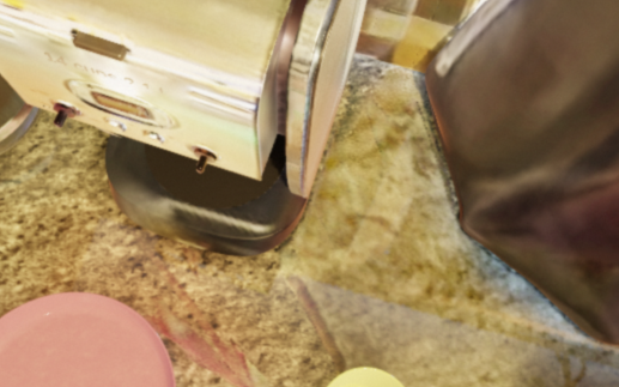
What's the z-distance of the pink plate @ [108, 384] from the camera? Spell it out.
Five hundred sixty-three millimetres.
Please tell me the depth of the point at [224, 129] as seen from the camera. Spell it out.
Three hundred twenty-seven millimetres.
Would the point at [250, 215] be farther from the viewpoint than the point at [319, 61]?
Yep.
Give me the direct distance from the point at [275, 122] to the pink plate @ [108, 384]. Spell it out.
Three hundred sixteen millimetres.
